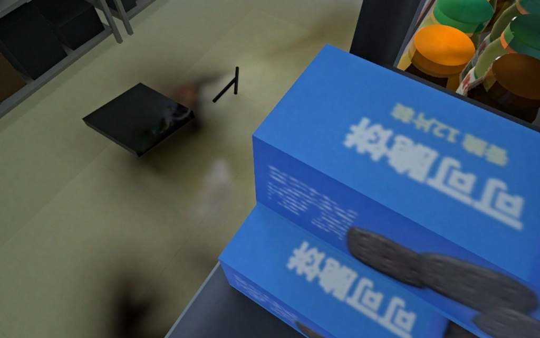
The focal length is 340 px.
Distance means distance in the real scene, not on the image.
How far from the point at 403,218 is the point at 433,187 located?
0.52 inches

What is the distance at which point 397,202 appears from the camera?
0.305 feet

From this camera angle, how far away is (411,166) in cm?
9.9

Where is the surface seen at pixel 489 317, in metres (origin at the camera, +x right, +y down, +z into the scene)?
(0.070, 0.047, 0.107)

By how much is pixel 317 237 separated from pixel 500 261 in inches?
2.59

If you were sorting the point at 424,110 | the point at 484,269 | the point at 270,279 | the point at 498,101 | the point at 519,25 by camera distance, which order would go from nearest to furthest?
the point at 484,269 → the point at 424,110 → the point at 270,279 → the point at 498,101 → the point at 519,25

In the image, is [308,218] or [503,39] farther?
[503,39]

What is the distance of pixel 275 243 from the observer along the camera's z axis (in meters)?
0.140

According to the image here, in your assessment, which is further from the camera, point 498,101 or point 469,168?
point 498,101

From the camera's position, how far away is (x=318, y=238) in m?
0.138

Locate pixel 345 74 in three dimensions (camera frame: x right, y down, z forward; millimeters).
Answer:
(26, -32, 117)

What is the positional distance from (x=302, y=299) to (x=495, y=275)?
6.6 centimetres

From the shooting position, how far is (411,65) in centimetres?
30.8

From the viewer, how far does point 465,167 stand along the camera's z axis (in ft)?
0.323

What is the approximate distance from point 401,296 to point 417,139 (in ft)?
0.210

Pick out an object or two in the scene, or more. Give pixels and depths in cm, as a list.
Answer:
- blue cookie box (283, 255): 13.7 cm

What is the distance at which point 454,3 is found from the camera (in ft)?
1.060

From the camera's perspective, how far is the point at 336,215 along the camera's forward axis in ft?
0.370
